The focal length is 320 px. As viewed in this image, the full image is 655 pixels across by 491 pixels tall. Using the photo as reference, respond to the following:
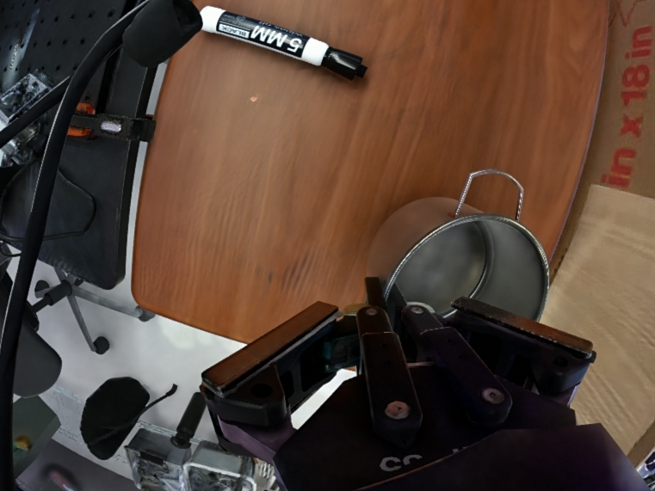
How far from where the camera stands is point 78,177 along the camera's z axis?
0.767ft

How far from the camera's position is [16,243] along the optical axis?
9.96 inches

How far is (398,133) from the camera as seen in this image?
0.209 meters

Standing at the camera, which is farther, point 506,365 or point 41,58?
point 41,58

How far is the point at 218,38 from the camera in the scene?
0.616 feet

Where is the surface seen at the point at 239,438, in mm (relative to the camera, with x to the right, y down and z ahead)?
(-25, 55, 79)

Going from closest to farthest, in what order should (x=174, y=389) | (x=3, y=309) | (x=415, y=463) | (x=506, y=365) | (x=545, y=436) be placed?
(x=545, y=436) < (x=415, y=463) < (x=506, y=365) < (x=3, y=309) < (x=174, y=389)

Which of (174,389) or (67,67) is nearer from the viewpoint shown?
(67,67)

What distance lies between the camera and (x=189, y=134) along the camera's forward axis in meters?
0.208

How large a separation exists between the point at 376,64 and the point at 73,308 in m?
1.378

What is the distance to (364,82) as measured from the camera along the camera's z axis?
199mm

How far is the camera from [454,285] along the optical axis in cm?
21.5

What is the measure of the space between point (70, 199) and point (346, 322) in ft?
0.942

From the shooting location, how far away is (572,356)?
8.2 cm

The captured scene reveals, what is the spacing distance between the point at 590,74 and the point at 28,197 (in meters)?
0.556

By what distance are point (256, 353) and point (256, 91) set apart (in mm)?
177

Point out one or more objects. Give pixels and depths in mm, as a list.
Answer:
- chair [35, 370]: 620 mm

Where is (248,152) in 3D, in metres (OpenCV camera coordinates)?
(-0.055, -0.064, 0.213)
